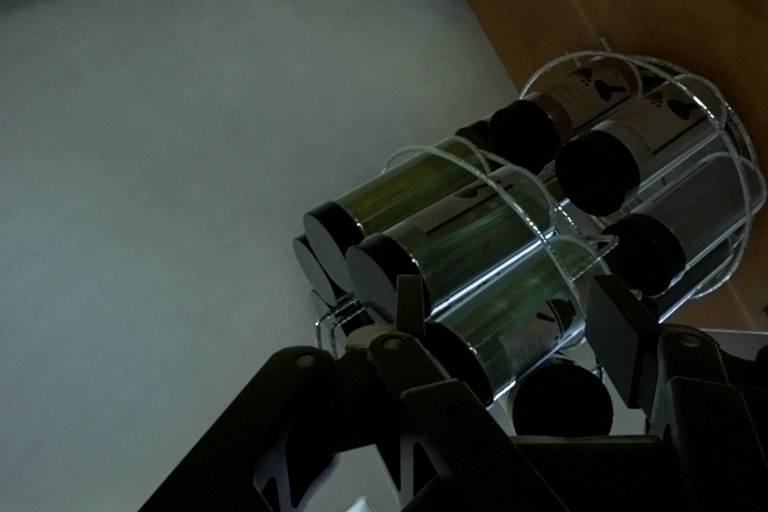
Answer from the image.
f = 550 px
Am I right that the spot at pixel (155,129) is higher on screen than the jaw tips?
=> Yep.
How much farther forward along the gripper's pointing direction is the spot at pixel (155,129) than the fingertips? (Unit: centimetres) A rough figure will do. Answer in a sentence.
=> The forward offset of the spot at pixel (155,129) from the gripper's fingertips along the tool axis is 22 cm.
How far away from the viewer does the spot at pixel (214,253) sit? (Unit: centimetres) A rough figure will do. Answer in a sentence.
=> The spot at pixel (214,253) appears at a camera distance of 37 cm.
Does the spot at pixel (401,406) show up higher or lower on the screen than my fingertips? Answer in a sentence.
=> The spot at pixel (401,406) is lower in the frame.
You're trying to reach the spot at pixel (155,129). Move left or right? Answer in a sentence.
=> In the photo, the spot at pixel (155,129) is found to the left of the gripper.
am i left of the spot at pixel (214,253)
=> Nope
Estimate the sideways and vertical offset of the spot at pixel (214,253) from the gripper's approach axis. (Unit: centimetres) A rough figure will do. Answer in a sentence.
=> Aligning the claw with the spot at pixel (214,253) in gripper coordinates takes 16 cm left and 6 cm down.
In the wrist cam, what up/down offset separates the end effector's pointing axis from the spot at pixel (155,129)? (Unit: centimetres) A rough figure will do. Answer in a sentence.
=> To line the gripper up with the spot at pixel (155,129) in its own frame, it must move 2 cm up.
